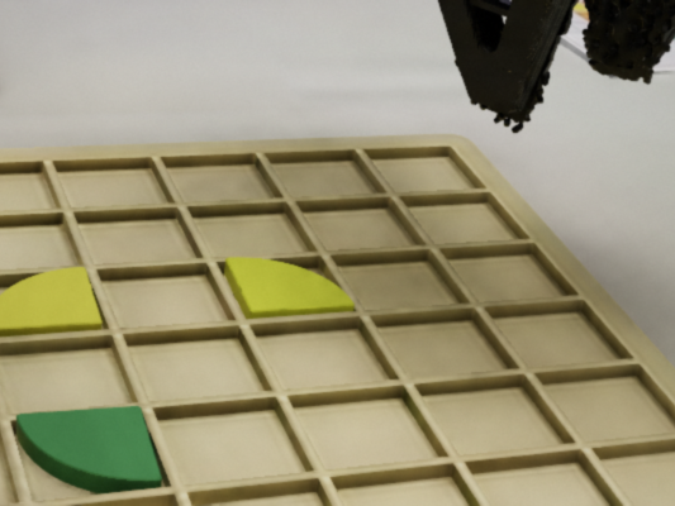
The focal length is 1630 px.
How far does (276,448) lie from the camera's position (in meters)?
0.344

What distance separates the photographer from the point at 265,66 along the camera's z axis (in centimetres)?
53.2

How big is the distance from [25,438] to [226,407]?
45 millimetres

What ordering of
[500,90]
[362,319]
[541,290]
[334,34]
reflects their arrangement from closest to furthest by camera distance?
[500,90] → [362,319] → [541,290] → [334,34]

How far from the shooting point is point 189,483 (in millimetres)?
330

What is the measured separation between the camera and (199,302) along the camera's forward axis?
0.393 meters

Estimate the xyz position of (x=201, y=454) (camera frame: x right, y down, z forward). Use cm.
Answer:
(-2.8, 4.2, 33.9)

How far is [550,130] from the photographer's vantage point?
0.512 m

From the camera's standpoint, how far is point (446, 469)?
0.340 m

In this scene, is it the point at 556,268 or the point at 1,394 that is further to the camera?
the point at 556,268

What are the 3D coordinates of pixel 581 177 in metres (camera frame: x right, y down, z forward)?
(0.073, -0.022, 0.484)

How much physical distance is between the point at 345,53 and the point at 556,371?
0.203 meters

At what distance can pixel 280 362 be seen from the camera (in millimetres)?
373

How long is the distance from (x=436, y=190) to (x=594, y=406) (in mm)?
108

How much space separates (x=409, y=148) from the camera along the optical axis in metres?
0.476

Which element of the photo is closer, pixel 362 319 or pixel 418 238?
pixel 362 319

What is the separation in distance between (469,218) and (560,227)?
27 mm
